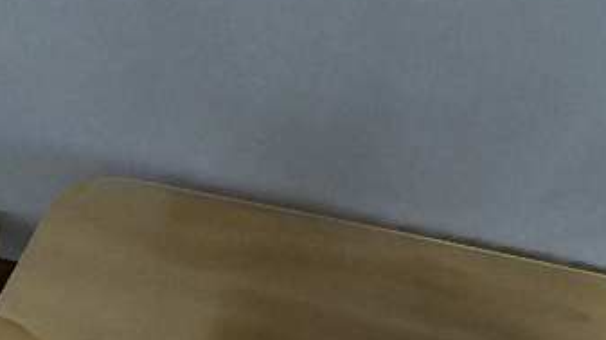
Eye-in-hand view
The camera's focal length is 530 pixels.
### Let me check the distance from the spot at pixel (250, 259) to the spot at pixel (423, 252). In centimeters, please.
About 15.8 cm.

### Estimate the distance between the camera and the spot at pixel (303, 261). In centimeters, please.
About 47.8 cm.

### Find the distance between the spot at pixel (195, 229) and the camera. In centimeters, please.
About 49.2 cm.

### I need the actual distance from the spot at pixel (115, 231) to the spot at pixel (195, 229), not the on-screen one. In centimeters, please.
About 7.3 cm.

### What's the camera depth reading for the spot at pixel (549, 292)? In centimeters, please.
About 46.5 cm.

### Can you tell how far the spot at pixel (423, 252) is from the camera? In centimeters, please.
About 48.2 cm.

